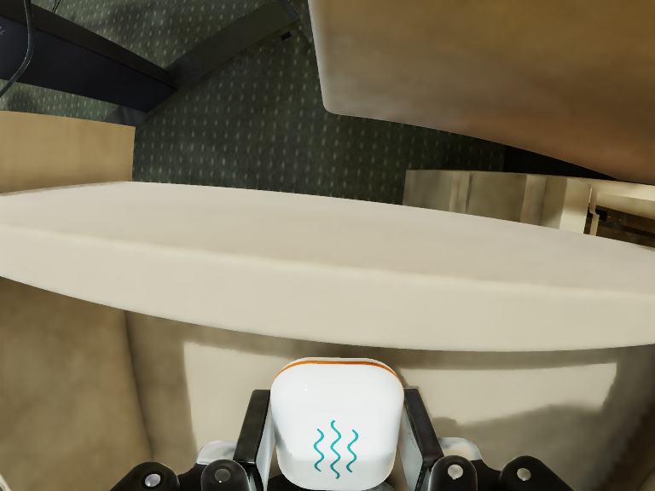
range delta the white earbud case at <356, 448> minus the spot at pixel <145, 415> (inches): -2.0
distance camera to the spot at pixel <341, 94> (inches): 15.7
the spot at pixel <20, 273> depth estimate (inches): 1.3
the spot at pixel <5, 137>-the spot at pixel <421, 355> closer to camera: spot at pixel <5, 137>
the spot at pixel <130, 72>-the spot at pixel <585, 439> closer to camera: spot at pixel <585, 439>
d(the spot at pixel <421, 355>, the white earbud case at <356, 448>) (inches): 2.1
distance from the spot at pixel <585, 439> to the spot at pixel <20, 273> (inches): 10.6
